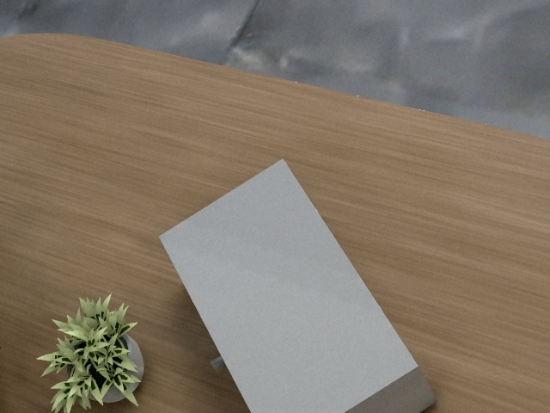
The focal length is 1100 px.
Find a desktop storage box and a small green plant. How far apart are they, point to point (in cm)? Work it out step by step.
Desktop storage box: pixel (269, 232), depth ~ 97.8 cm
Small green plant: pixel (106, 365), depth ~ 98.2 cm
Offset in the image plane ~ 18.7 cm
Depth offset = 98.2 - 97.8 = 0.4 cm
Total distance = sqrt(offset in the image plane**2 + depth offset**2) = sqrt(18.7**2 + 0.4**2) = 18.7 cm
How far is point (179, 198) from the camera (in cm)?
113.1
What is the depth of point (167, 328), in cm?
105.9
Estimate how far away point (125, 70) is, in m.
1.244
